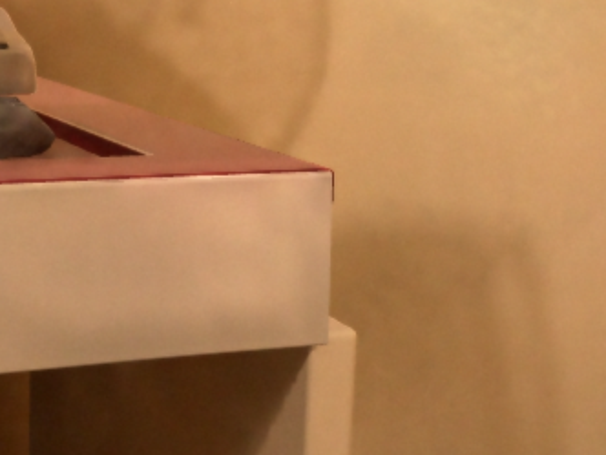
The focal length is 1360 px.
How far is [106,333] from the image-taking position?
483 mm

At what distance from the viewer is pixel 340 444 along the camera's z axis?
533mm

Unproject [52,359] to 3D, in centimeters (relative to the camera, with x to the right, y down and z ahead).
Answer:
(-8.8, 4.6, 47.7)

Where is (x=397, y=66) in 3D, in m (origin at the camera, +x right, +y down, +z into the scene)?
(0.071, -0.122, 1.039)

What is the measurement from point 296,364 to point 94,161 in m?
0.112

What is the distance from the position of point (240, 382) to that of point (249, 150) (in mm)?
105

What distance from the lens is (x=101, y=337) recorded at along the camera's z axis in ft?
1.584

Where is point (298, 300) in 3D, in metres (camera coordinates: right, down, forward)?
(-0.002, 0.027, 0.512)

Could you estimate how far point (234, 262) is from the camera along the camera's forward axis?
0.498 m

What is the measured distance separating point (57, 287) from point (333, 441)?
0.129 metres

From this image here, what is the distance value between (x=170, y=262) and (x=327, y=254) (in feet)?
0.203

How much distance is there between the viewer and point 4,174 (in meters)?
0.473

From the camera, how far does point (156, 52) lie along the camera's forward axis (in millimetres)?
961

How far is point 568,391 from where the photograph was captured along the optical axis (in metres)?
1.155

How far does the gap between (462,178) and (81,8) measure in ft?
1.095

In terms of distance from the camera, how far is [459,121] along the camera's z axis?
1069 millimetres

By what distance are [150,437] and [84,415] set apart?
0.131 meters

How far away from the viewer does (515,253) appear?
111.0 centimetres
